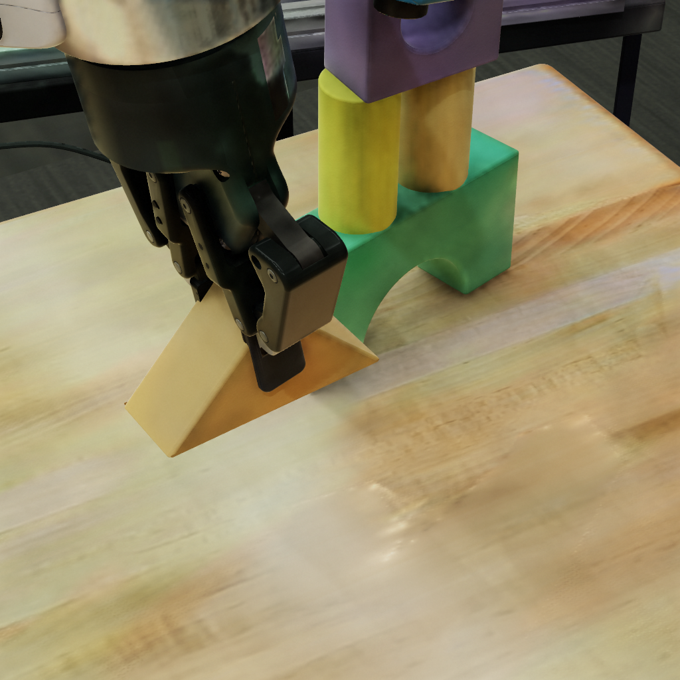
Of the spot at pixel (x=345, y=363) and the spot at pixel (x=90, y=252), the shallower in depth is the spot at pixel (x=345, y=363).
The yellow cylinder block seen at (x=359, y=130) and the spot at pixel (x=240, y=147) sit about 196 mm from each other.
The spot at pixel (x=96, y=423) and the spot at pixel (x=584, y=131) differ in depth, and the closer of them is the spot at pixel (x=96, y=423).
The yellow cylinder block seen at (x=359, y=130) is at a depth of 728 mm.
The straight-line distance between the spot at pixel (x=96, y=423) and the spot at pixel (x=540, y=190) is 306 mm.
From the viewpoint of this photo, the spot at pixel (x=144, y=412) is 646 mm away.
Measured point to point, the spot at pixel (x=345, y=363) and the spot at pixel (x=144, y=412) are 86 mm apart.
